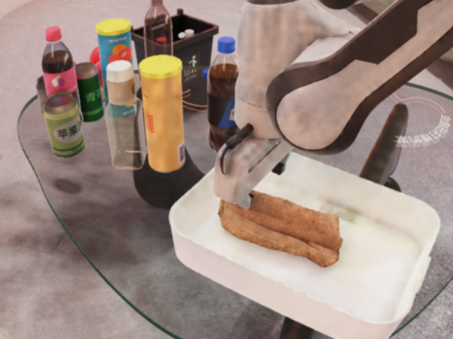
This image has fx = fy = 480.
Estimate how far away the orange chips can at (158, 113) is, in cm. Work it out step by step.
True size ≈ 6.7 cm
Opposite edges: (143, 114), (183, 113)
Apparent size = sqrt((183 - 143)^2 + (114 - 113)^2) = 40 px
Depth = focal length * true size / apparent size = 480 * 6.7 / 40 = 80.4 cm
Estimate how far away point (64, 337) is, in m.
0.946
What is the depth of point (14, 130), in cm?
157.7
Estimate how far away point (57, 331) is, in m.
0.958
